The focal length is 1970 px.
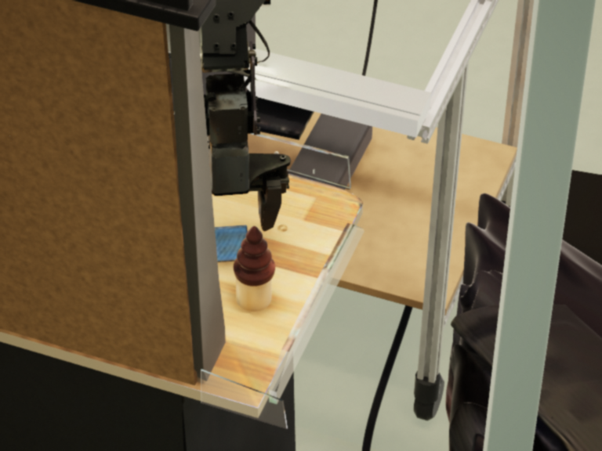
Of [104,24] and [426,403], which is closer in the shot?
[104,24]

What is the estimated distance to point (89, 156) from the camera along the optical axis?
138.6 centimetres

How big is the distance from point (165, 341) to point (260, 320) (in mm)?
103

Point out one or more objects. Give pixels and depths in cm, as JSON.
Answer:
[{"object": "dark red toy tree", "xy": [252, 271], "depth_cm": 154.2}]

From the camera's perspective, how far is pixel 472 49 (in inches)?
72.84

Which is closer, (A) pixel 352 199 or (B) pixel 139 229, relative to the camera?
(B) pixel 139 229

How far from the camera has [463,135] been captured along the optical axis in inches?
89.97

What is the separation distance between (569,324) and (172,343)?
12.73 inches

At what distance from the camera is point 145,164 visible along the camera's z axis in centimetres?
137.1

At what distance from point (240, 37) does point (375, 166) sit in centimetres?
78.1

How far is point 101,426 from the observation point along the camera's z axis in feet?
5.231

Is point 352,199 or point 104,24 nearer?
point 104,24

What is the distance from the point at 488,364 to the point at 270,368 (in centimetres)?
17.2

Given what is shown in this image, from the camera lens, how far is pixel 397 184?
222.4 centimetres

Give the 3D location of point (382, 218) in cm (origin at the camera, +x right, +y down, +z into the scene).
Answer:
(9.0, -0.8, 218.4)

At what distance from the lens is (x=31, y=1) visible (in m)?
1.306

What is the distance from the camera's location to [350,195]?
1.673m

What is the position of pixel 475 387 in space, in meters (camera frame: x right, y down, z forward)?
(0.138, 0.128, 1.560)
